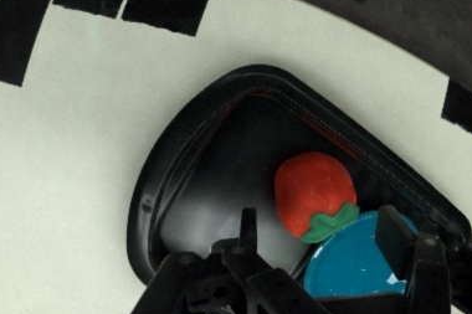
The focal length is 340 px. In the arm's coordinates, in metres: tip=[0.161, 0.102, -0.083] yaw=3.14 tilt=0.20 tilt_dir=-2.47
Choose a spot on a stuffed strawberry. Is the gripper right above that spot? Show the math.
Stuffed strawberry: pixel (307, 209)
Where the gripper would land: (308, 210)
Gap right in the picture ~ 0.000 m
Gap up in the picture ~ 0.001 m
Picture right, in the arm's axes = (cos(yaw), sin(yaw)) = (cos(3.14), sin(3.14)) = (-1.000, 0.002)
Picture up, in the arm's axes = (-sin(yaw), cos(yaw)) = (-0.002, -1.000)
Move = gap right * picture right + gap up * picture up = 0.000 * (-1.000, 0.002) + 0.001 * (-0.002, -1.000) = (0.000, -0.001) m
Goal = tip + move = (0.161, 0.102) + (0.000, -0.001) = (0.161, 0.101) m
Length of the move = sqrt(0.000**2 + (-0.001)**2) = 0.001 m
Lined up (within 0.02 m)? 0.001 < 0.02, so yes
